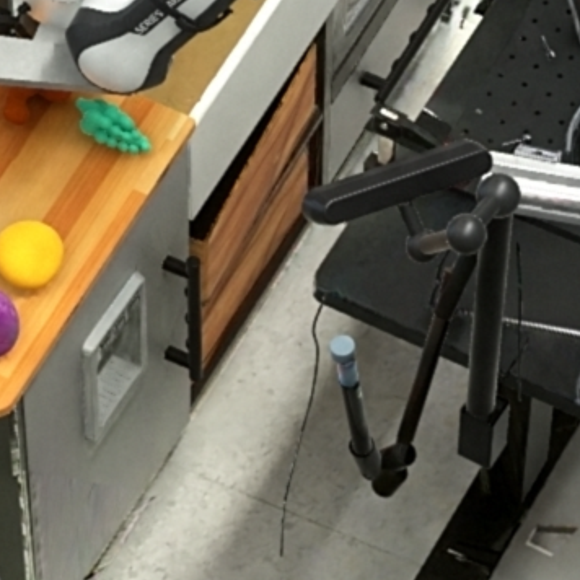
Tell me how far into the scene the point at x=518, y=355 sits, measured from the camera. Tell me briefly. Along the camera's viewing axis, the point at x=518, y=355 is 363 centimetres out.
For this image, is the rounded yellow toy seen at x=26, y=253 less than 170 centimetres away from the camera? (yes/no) no
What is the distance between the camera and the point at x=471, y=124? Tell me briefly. The camera sees the point at x=471, y=124 at a depth of 385 centimetres.
